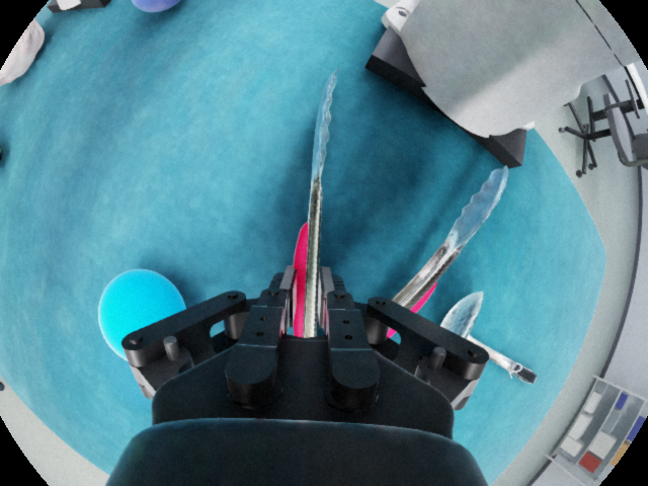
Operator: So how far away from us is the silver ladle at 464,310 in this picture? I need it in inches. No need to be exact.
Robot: 6
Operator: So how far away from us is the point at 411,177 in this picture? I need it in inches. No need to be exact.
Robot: 7
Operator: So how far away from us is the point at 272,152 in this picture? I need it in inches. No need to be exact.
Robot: 7
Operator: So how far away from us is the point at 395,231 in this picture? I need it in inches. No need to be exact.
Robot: 7
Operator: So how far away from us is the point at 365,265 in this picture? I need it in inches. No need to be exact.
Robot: 7
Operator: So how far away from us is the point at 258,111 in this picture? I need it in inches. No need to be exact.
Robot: 6
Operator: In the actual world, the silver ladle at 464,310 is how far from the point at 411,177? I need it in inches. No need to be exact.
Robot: 4
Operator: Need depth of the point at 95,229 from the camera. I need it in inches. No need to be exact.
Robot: 6
